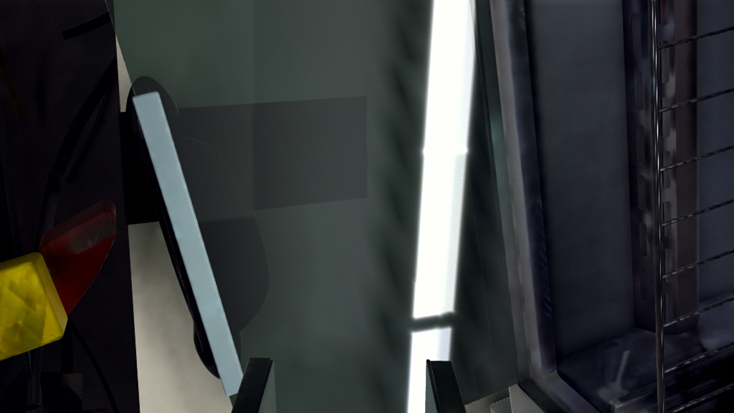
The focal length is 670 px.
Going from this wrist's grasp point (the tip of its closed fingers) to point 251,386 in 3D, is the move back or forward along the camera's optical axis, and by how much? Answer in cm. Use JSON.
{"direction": "back", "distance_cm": 2.0}

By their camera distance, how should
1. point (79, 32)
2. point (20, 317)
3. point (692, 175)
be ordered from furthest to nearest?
point (79, 32)
point (692, 175)
point (20, 317)

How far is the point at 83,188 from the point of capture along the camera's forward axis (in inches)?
40.20

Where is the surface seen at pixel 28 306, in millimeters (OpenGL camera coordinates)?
(-124, -36, -245)

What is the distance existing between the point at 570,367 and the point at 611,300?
0.04m

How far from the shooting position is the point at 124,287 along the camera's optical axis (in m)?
1.09

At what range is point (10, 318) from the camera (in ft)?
0.80

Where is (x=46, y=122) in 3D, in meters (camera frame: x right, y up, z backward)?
(-0.466, 0.122, -0.977)

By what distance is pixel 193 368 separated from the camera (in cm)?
33.1

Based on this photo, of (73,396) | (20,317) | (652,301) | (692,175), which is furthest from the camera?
(73,396)

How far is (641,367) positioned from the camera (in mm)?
337

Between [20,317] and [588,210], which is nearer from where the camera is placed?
[20,317]

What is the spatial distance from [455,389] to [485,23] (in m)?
0.17

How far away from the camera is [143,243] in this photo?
30.4cm

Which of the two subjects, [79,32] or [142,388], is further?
[79,32]

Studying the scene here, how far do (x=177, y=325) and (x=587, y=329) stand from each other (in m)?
0.21

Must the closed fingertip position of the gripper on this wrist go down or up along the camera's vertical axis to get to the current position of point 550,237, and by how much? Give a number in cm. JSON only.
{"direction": "up", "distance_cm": 3.7}

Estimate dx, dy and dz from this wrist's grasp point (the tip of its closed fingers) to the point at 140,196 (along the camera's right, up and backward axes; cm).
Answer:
(-9.6, 5.7, -10.6)

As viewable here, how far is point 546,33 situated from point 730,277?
0.19m

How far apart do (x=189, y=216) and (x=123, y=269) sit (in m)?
0.89

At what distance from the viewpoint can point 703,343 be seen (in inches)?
13.60

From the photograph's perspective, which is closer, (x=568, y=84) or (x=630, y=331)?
(x=568, y=84)

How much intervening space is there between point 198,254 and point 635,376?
0.22 metres

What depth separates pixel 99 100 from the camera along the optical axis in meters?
0.38

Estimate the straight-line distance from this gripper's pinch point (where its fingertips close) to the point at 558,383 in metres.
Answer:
0.18

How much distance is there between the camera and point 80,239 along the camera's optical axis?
0.891 ft

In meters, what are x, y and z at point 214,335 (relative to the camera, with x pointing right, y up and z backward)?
(-0.063, -0.053, -0.277)
